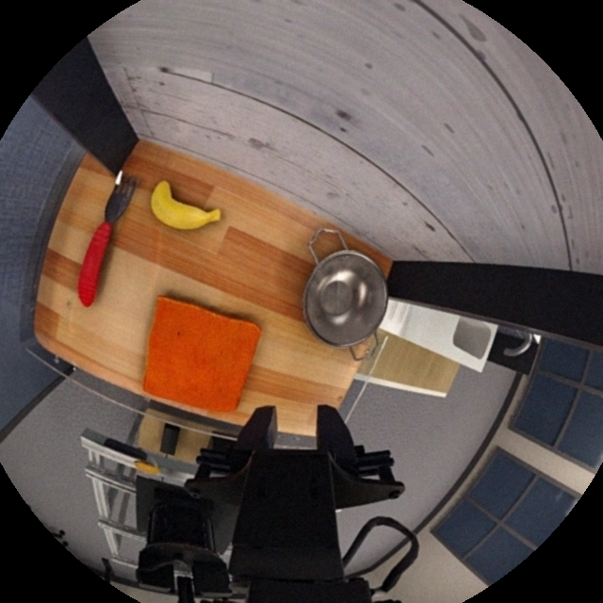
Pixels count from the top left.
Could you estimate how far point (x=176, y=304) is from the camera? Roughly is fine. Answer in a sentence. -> From where the picture was taken, point (x=176, y=304) is about 19 centimetres away.
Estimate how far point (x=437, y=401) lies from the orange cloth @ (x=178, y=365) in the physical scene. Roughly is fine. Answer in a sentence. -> A string stretched from the orange cloth @ (x=178, y=365) to point (x=437, y=401) would measure 165 centimetres.
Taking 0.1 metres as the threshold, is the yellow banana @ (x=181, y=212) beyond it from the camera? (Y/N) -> Y
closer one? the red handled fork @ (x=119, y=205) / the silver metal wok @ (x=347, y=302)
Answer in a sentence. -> Depth-wise, of the red handled fork @ (x=119, y=205) and the silver metal wok @ (x=347, y=302), the nearer is the red handled fork.
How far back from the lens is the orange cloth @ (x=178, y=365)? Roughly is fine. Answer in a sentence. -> In this image, the depth of the orange cloth @ (x=178, y=365) is roughly 20 centimetres.
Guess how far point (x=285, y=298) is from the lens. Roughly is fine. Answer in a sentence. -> From the lens, point (x=285, y=298) is about 24 centimetres away.
